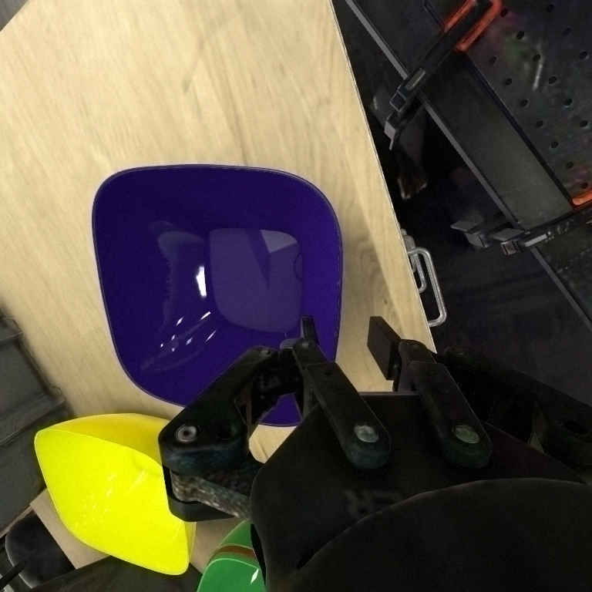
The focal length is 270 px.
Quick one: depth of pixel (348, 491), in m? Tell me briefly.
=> 0.062 metres, roughly.
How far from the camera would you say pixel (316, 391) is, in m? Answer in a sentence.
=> It's about 0.090 metres away.
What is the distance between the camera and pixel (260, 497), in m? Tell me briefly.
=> Around 0.062 metres.
